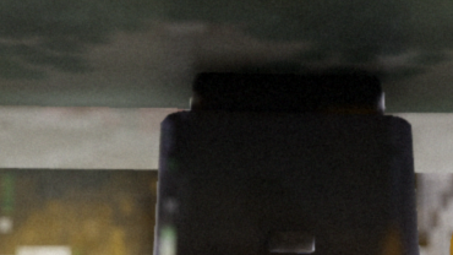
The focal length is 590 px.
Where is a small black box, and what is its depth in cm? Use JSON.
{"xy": [337, 194], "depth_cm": 10.7}
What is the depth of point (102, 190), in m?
0.132
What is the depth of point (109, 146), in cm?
21.3
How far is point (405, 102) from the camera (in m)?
0.132
